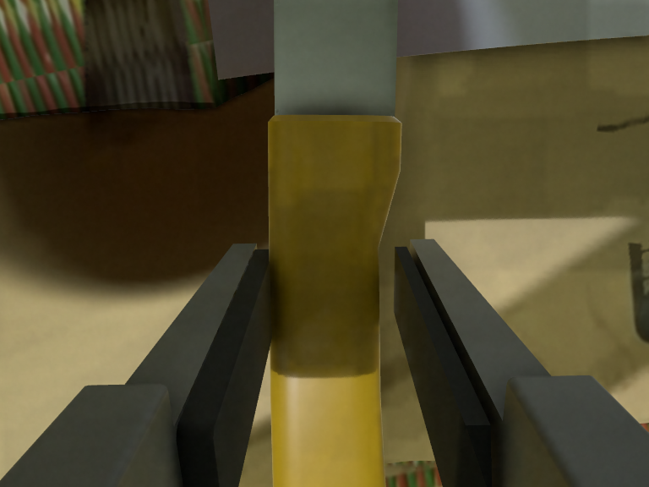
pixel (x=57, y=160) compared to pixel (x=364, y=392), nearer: pixel (x=364, y=392)
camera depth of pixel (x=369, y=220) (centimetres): 7.2
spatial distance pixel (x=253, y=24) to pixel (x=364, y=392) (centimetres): 8.9
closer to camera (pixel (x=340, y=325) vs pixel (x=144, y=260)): pixel (x=340, y=325)
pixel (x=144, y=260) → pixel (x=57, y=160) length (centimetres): 3.5
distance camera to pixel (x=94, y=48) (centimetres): 13.1
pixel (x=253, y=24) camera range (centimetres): 11.5
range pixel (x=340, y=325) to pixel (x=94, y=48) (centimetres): 10.9
